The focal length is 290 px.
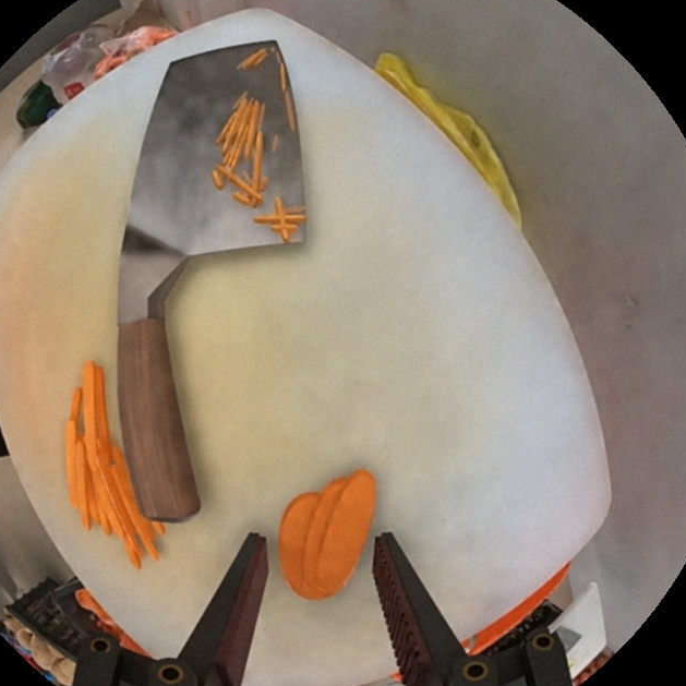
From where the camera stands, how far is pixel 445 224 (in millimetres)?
131

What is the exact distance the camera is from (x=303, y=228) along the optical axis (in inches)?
4.57

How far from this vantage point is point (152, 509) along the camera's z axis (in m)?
0.087

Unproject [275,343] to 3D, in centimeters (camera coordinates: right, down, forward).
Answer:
(-2.8, 0.0, 11.8)

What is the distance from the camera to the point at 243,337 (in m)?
0.117

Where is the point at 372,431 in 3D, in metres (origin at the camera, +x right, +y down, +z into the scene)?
(0.013, 0.037, 0.119)

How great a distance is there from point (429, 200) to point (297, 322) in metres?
0.090

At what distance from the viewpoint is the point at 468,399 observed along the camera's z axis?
12.4 centimetres

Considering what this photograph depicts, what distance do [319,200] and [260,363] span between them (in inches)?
3.13

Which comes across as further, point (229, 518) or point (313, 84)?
point (313, 84)

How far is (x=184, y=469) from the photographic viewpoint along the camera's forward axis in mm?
96

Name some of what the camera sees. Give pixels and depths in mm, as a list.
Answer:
- cleaver (233, 157): 115 mm
- carrot strip (72, 480): 96 mm
- carrot slice (315, 515): 107 mm

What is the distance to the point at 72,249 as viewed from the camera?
0.111 m

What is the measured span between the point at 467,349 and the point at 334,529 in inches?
3.84

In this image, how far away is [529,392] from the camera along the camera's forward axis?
0.418 feet

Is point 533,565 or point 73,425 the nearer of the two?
point 73,425

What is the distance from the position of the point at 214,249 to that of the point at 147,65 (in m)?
0.228

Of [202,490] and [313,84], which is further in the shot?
[313,84]
